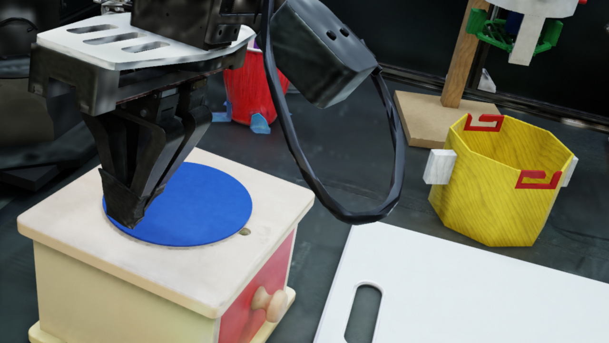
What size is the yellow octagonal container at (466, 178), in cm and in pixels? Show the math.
True size ≈ 12.9 cm
Edge pixels: (433, 149), (553, 204)
Size in the image = √((553 - 433)² + (204 - 149)²) = 132 px
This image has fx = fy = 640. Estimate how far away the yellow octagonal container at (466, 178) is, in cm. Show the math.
Distance = focal length · true size / size in the image = 640 · 12.9 / 132 = 62.5 cm
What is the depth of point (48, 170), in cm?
60.9
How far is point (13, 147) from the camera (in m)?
0.63
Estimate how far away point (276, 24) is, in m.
0.29
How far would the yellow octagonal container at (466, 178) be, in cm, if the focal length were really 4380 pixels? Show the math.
Distance = focal length · true size / size in the image = 4380 · 12.9 / 132 = 428.0 cm
